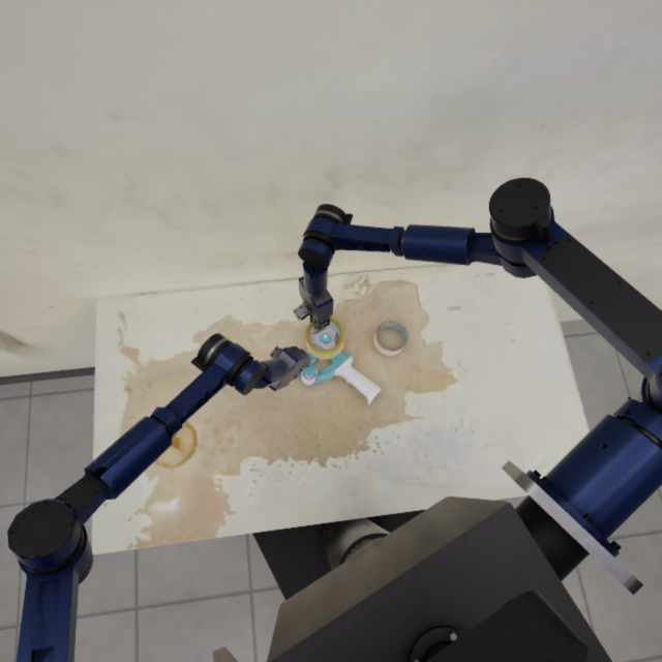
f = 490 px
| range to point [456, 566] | 48.9 centimetres. |
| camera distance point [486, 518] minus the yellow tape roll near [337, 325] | -68.7 centimetres. |
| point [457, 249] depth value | 75.7 centimetres. |
